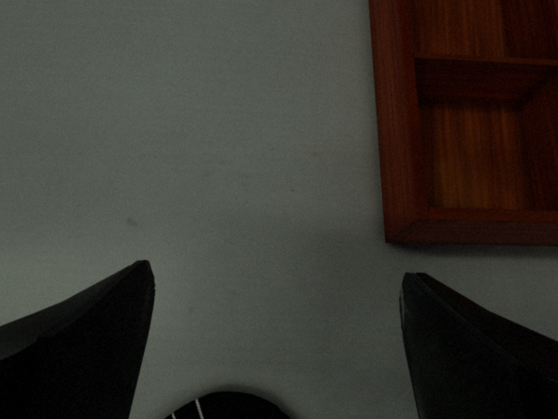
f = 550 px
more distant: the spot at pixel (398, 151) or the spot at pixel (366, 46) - the spot at pixel (366, 46)
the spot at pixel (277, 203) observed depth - 30.6 cm
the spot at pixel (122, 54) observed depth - 32.0 cm
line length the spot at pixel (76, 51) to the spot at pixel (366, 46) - 17.4 cm
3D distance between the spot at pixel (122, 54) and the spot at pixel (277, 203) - 12.6 cm
